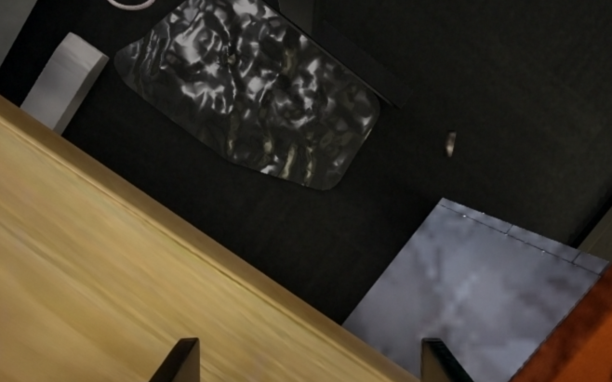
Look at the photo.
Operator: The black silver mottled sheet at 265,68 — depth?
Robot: Relative to the camera, the black silver mottled sheet at 265,68 sits at a depth of 86.3 centimeters.
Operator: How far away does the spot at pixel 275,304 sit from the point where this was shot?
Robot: The spot at pixel 275,304 lies at roughly 20.0 centimeters from the camera.
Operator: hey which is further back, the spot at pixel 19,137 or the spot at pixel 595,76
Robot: Between the spot at pixel 19,137 and the spot at pixel 595,76, the greater distance from the camera belongs to the spot at pixel 595,76.
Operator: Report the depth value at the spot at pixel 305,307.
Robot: In camera coordinates, the spot at pixel 305,307 has a depth of 22.1 centimeters.
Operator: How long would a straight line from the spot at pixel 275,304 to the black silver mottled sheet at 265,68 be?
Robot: A straight line from the spot at pixel 275,304 to the black silver mottled sheet at 265,68 would be 75.2 centimeters long.
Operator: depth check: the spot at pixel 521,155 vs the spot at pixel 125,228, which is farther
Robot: Comparing the spot at pixel 521,155 with the spot at pixel 125,228, the object at greater depth is the spot at pixel 521,155.
